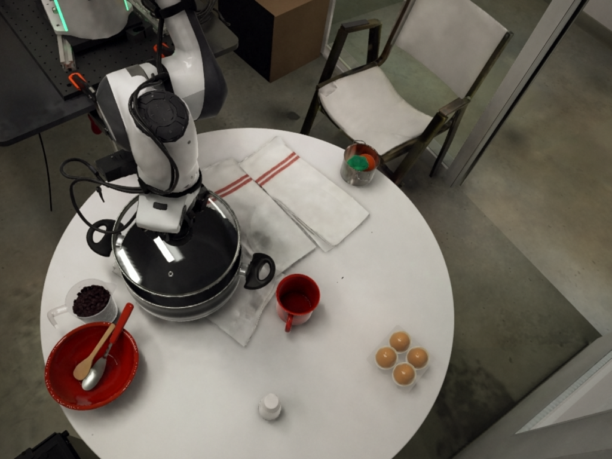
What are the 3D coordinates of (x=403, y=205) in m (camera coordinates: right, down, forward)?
(0.251, -0.063, 1.186)

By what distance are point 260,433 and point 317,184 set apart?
0.598 m

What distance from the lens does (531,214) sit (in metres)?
2.137

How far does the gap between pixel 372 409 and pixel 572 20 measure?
1341 mm

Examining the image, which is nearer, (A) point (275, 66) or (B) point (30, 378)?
(B) point (30, 378)

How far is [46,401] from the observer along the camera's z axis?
4.852 ft

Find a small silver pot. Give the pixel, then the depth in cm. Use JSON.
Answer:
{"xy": [351, 177], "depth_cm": 117.0}

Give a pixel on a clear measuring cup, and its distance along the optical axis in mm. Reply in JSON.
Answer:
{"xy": [106, 315], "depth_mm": 893}

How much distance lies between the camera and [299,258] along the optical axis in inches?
41.72

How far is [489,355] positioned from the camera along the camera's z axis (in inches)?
68.90

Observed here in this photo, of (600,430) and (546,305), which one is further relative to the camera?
(546,305)

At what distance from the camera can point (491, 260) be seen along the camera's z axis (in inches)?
77.76

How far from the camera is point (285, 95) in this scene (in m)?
2.337

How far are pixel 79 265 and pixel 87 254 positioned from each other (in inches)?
1.20

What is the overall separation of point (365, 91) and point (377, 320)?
1.154 m

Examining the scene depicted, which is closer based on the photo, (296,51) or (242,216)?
(242,216)

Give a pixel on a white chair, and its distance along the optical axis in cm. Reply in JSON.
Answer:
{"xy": [449, 34], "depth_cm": 175.0}

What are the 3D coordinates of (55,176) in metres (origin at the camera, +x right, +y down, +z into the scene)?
(-1.046, -0.221, 1.917)

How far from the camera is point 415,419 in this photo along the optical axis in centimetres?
91.5

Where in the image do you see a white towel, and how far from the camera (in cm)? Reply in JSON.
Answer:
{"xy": [275, 177], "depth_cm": 117.3}

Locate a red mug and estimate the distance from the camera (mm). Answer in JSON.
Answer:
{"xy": [296, 289], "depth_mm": 1013}

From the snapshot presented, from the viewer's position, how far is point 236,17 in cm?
226.0

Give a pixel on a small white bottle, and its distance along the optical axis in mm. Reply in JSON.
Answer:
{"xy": [269, 404], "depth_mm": 829}
